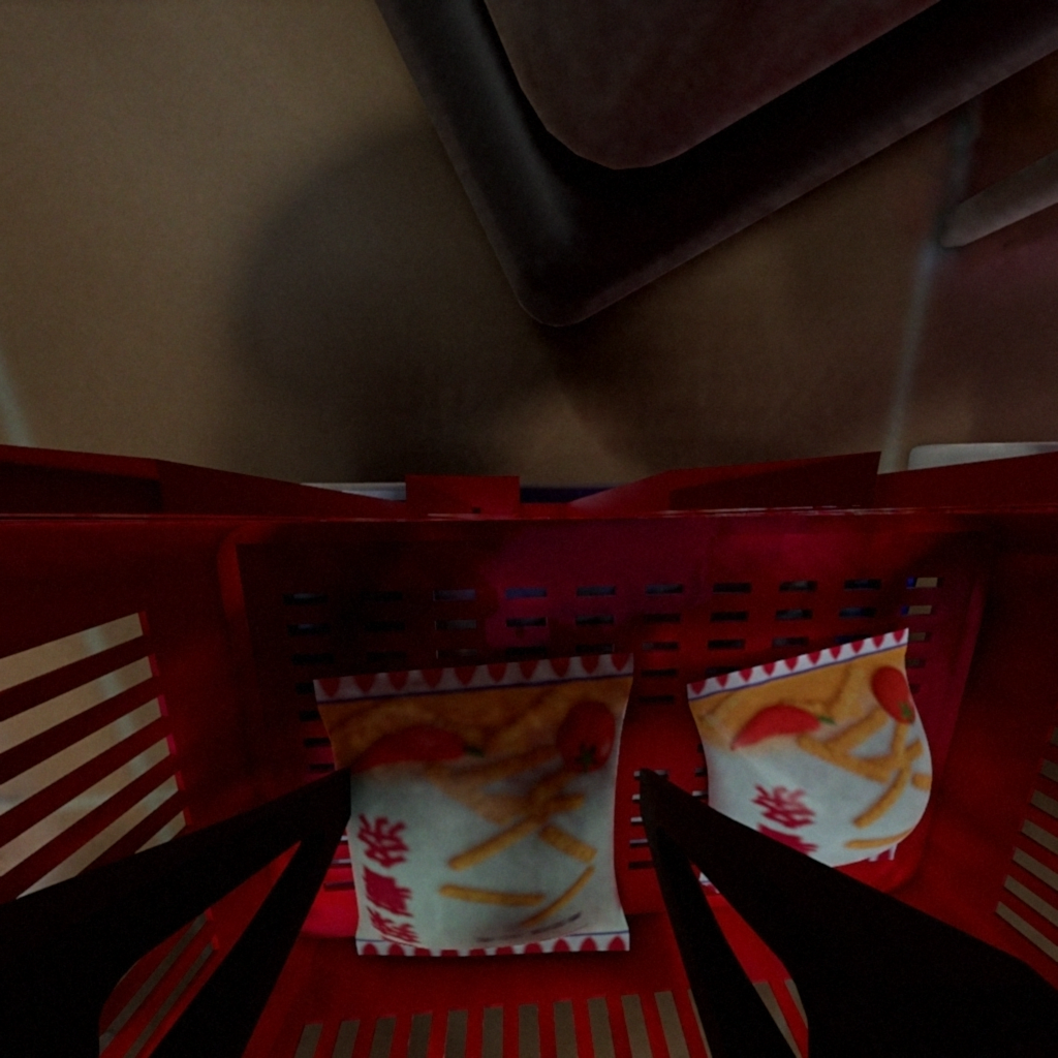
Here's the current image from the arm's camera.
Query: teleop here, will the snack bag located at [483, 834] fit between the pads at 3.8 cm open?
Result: Nope.
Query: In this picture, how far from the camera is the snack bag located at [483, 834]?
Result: 9.8 cm.
